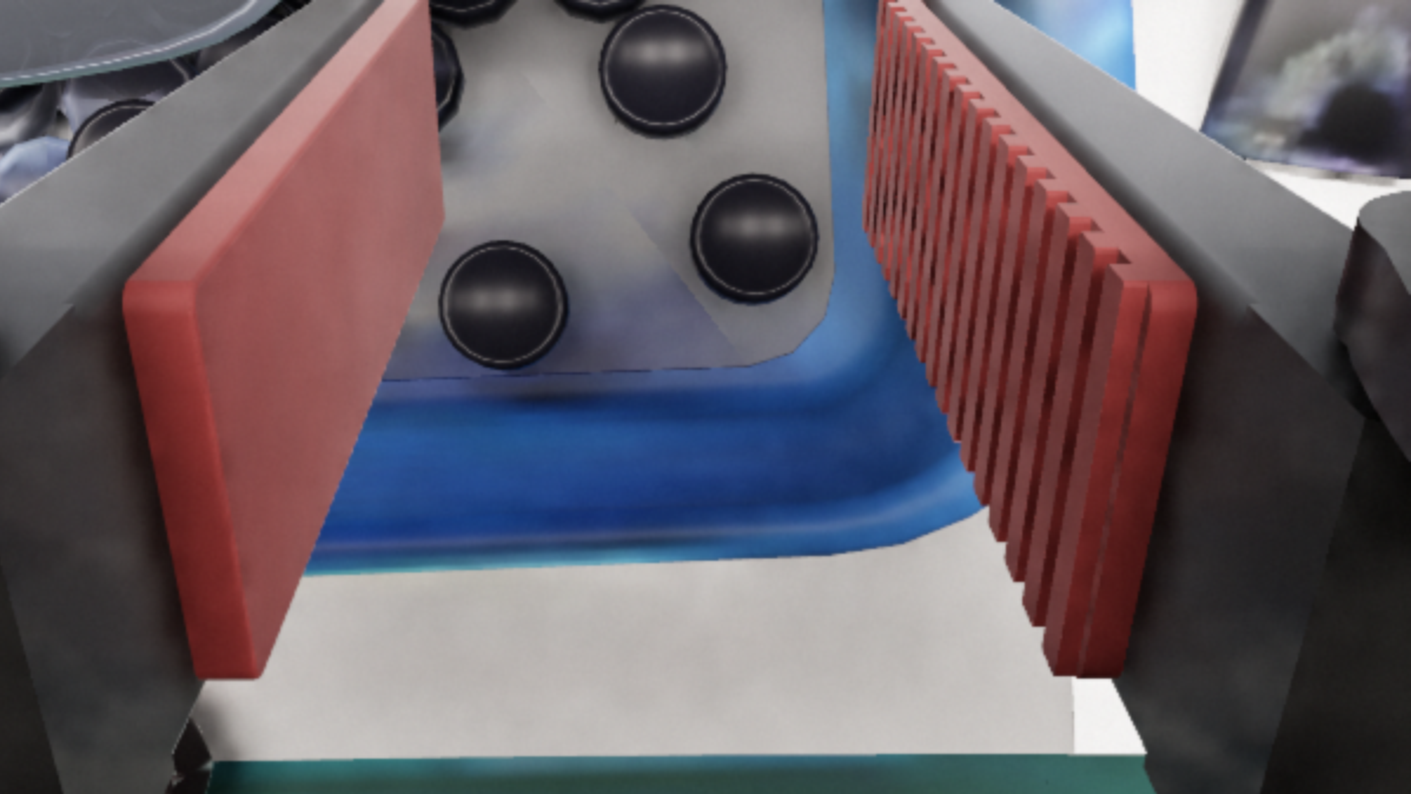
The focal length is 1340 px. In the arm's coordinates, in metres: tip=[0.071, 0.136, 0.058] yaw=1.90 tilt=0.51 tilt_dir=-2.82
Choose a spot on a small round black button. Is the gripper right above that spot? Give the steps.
Small round black button: at (656, 55)
Where the gripper would land: (647, 218)
Offset right in the image ≈ 0.001 m
Offset up in the image ≈ 0.020 m
Image right, in the arm's axes = (cos(yaw), sin(yaw)) = (cos(1.90), sin(1.90)) = (-0.323, 0.946)
Image up, in the arm's axes = (-sin(yaw), cos(yaw)) = (-0.946, -0.323)
Move = offset right * image right + offset up * image up = 0.001 * (-0.323, 0.946) + 0.020 * (-0.946, -0.323) = (-0.019, -0.006) m
Target = tip + move = (0.071, 0.136) + (-0.019, -0.006) = (0.052, 0.130) m
Distance to move = sqrt((-0.019)^2 + (-0.006)^2) = 0.01992 m
Lined up (within 0.02 m)? 0.01992 < 0.02, so yes
